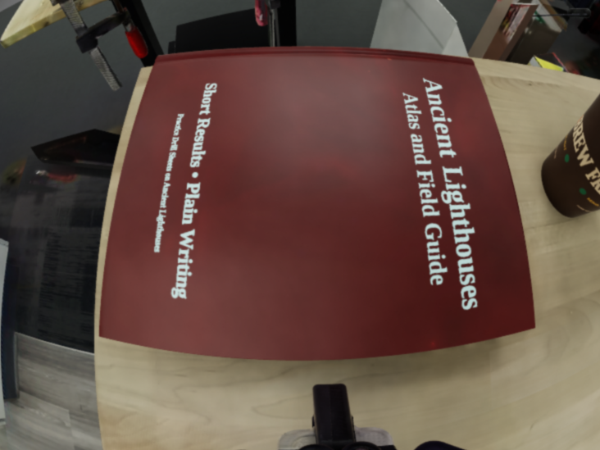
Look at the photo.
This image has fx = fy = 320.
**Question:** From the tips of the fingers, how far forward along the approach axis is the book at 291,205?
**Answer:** 51 mm

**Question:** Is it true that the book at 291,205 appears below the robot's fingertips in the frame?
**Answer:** No

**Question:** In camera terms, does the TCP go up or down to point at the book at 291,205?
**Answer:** Up

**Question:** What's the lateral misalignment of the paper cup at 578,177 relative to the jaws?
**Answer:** 181 mm to the right

